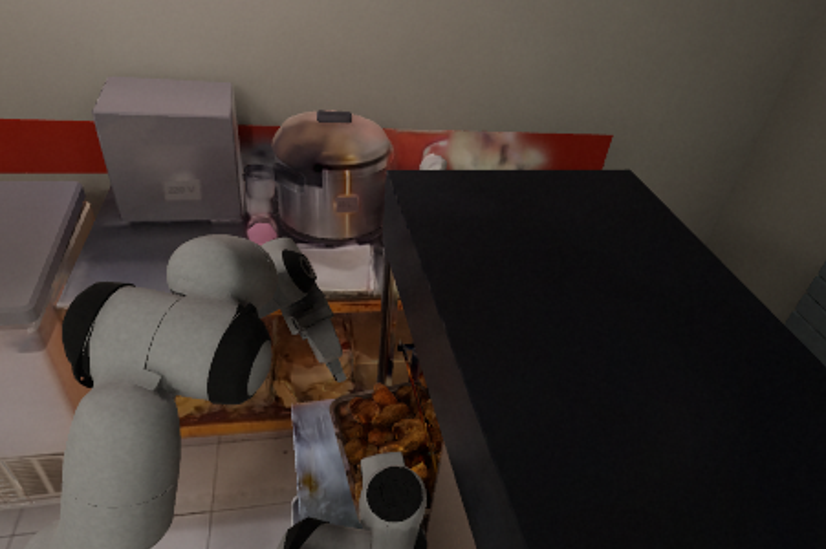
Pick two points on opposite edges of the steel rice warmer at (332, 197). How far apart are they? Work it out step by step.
Physical size ≈ 43.5 cm
Endpoints: (332, 110), (332, 245)
Size in pixels = 245 - 110 = 135 px
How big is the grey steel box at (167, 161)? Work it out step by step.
Physical size ≈ 46.2 cm
Endpoints: (167, 79), (167, 221)
Size in pixels = 221 - 79 = 142 px
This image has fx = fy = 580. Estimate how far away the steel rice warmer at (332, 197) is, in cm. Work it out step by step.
Depth = focal length * physical size / size in pixels = 580 * 43.5 / 135 = 186.9 cm
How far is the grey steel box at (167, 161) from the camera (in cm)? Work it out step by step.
Depth = focal length * physical size / size in pixels = 580 * 46.2 / 142 = 188.7 cm
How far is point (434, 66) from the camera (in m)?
2.198
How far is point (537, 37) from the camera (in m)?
2.232
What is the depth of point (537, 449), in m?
0.569
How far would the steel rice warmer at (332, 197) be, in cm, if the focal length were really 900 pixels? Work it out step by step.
Depth = focal length * physical size / size in pixels = 900 * 43.5 / 135 = 290.0 cm
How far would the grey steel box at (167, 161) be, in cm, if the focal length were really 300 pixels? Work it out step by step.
Depth = focal length * physical size / size in pixels = 300 * 46.2 / 142 = 97.6 cm
